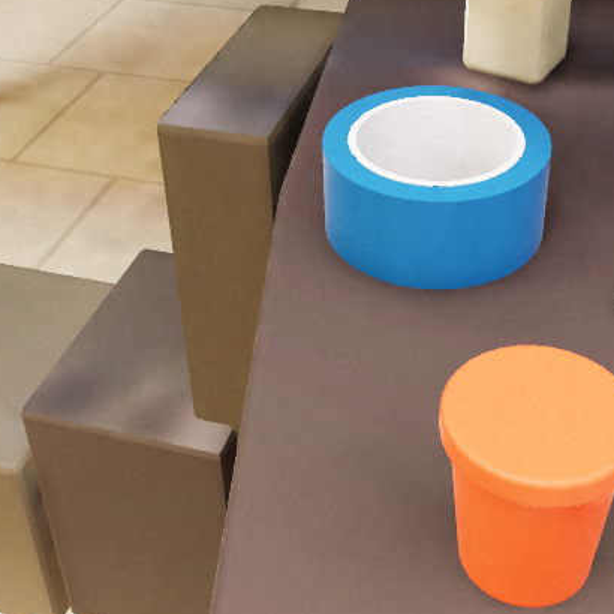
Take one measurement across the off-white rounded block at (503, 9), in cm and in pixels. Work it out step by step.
Real size ≈ 6.0 cm
Opposite edges: (466, 5), (568, 16)
Size in pixels = sqrt((568 - 466)^2 + (16 - 5)^2) = 103 px
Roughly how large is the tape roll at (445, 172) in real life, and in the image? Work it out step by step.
Real size ≈ 9.7 cm
Opposite edges: (323, 187), (546, 187)
Size in pixels = 546 - 323 = 223 px
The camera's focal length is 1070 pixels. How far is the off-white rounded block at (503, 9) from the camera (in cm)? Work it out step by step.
Depth = focal length * real size / size in pixels = 1070 * 6.0 / 103 = 62.3 cm
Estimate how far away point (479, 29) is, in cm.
61.5
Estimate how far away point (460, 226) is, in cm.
44.7
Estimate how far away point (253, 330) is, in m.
0.75
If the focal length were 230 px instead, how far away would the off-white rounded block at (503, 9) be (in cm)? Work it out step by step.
Depth = focal length * real size / size in pixels = 230 * 6.0 / 103 = 13.4 cm
